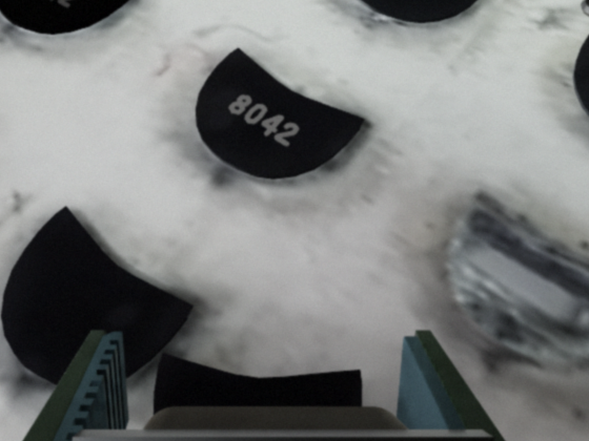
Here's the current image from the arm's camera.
The spot at pixel (405, 120) — depth? (Unit: metres) Reply in plain English. Around 0.205 m.
the camera and the spot at pixel (411, 218) less than 0.37 m apart? True or false? true
What's the 3D distance the spot at pixel (411, 218) to the spot at pixel (407, 103)? (Unit: metres) Reply in plain English. Approximately 0.045 m.
Kindly provide the distance between the spot at pixel (183, 24) and the spot at pixel (57, 165). (Unit: metres) Reply in plain English. About 0.072 m apart.
